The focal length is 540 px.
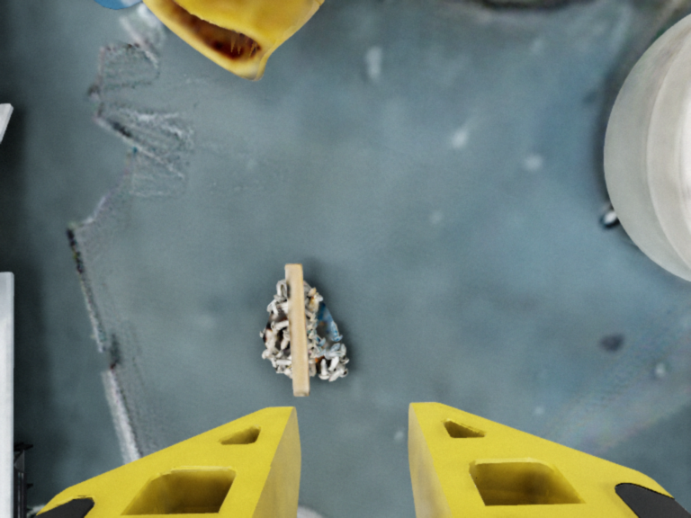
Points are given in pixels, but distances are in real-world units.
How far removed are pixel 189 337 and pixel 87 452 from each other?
0.06m

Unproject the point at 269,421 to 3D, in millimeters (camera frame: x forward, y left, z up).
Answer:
(84, 12, -25)

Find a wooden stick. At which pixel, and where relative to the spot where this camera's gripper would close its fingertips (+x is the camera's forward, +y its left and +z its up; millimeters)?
[300,387], offset (87, 16, -13)

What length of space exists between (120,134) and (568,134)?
0.491 feet

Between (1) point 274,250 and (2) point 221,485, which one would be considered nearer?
(2) point 221,485

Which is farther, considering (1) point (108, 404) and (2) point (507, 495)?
(1) point (108, 404)

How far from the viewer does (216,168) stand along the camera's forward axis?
185 mm

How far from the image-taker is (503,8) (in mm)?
169

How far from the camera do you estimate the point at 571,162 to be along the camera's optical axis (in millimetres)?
175

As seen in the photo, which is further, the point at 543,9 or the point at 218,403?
the point at 218,403

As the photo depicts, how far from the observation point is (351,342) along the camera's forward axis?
192mm

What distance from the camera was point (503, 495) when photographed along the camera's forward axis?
0.240 ft

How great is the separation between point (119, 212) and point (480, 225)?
12.5 cm

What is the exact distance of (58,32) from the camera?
0.18m

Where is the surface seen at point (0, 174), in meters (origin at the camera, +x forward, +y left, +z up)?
(0.192, 0.122, 0.030)

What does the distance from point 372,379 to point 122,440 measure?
3.90 inches

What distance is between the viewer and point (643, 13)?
0.17 m

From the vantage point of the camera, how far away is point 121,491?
0.216 feet
